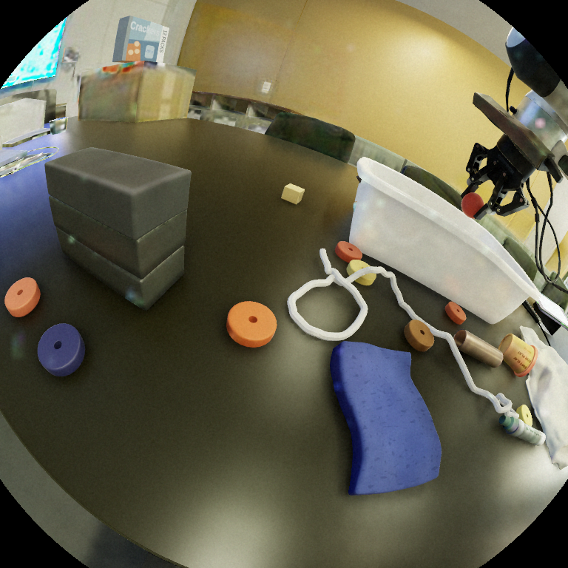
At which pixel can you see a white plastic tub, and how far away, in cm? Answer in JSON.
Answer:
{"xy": [470, 277], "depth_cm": 25.7}

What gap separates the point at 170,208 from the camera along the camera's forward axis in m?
0.130

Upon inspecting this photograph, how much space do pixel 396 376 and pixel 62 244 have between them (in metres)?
0.308

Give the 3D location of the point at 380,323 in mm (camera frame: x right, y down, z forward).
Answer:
(95, 39, 218)

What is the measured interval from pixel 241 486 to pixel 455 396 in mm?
205

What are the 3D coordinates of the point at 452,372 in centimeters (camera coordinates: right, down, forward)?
(17.7, 9.3, 19.4)

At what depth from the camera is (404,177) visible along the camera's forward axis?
415 mm

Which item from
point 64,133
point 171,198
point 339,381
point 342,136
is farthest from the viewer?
point 342,136

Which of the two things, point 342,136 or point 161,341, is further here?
point 342,136

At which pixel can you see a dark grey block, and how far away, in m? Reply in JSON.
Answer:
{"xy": [121, 194], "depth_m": 0.095}

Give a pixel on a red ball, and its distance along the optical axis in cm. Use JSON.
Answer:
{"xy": [468, 209], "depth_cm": 30.6}

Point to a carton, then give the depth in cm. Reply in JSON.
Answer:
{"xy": [134, 99], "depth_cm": 64.0}

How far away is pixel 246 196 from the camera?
0.346 m

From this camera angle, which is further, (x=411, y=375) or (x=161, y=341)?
(x=411, y=375)

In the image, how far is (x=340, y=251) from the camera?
0.281 meters

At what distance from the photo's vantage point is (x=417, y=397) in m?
0.143

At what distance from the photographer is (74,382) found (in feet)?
0.312

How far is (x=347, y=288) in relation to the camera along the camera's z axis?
8.64 inches

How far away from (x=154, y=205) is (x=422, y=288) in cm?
33.4

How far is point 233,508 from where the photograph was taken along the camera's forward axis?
8.0cm

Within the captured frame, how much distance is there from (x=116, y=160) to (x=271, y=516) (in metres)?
0.237
